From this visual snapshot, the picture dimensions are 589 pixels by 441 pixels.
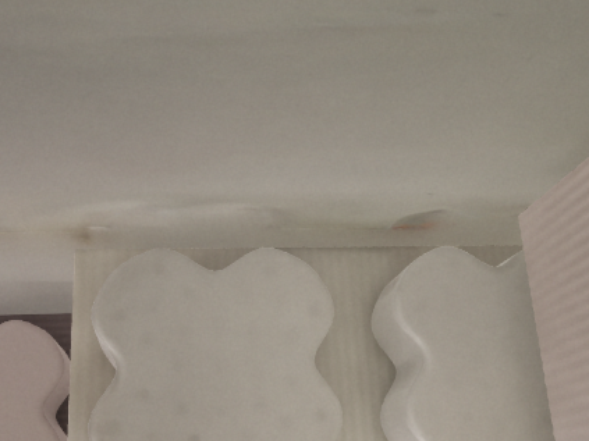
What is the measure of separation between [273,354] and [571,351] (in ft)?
0.451

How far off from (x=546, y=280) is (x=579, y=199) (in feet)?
0.153

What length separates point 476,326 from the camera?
0.372 meters

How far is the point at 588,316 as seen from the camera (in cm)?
30.0

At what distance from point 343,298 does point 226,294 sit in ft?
0.283

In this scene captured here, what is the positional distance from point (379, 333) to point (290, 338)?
69 millimetres

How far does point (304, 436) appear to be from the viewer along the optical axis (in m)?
0.338

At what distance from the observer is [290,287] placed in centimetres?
36.3

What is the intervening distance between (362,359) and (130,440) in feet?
0.459

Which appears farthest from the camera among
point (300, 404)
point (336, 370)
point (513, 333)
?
point (336, 370)

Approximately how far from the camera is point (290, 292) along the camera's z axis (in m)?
0.362

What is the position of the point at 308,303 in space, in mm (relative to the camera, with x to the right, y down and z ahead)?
(7, 42, 362)

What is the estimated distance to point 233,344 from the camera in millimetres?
348

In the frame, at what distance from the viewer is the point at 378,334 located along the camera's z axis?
1.326ft

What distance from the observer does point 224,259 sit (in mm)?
413

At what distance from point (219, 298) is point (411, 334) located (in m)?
0.100

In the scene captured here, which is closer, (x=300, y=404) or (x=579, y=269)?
(x=579, y=269)

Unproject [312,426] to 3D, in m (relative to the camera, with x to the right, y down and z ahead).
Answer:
(0.009, 0.098, 0.340)

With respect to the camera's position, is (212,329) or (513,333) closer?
(212,329)

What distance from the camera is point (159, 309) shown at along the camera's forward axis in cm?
34.9

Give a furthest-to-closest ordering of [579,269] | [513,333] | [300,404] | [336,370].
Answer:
[336,370] → [513,333] → [300,404] → [579,269]

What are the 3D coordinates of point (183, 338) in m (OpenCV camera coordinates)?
(-0.053, 0.057, 0.346)
